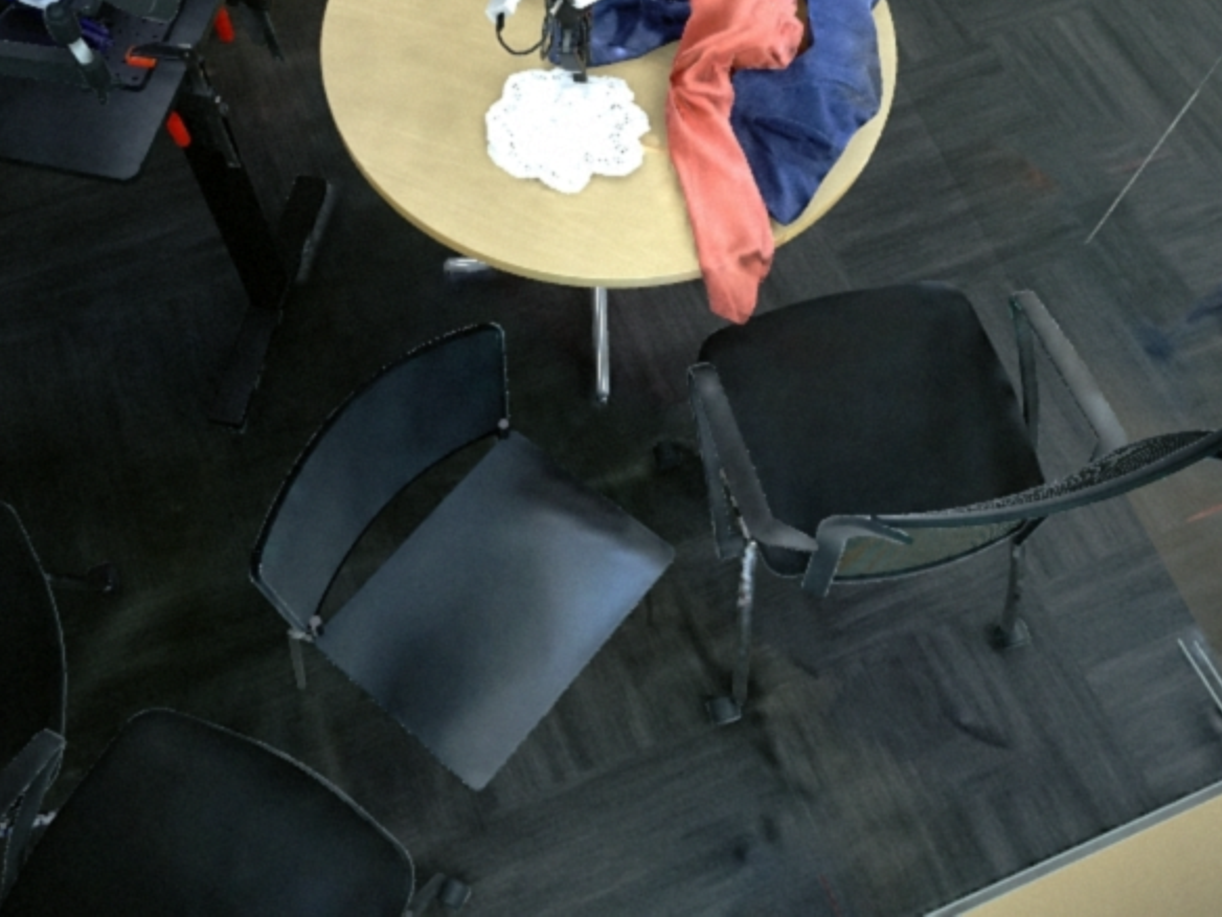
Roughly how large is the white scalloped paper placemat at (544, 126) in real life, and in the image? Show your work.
True span ≈ 23.8 cm
Endpoints: (485, 116), (640, 143)
Span in pixels = √((640 - 485)² + (143 - 116)²) = 157 px
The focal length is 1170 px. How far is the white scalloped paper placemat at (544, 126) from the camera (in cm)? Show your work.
Depth = focal length × true span / span in pixels = 1170 × 23.8 / 157 = 177.4 cm
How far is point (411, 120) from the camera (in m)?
1.778
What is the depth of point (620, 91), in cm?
177.9
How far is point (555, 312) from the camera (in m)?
2.461
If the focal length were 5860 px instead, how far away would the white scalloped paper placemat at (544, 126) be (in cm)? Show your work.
Depth = focal length × true span / span in pixels = 5860 × 23.8 / 157 = 888.3 cm
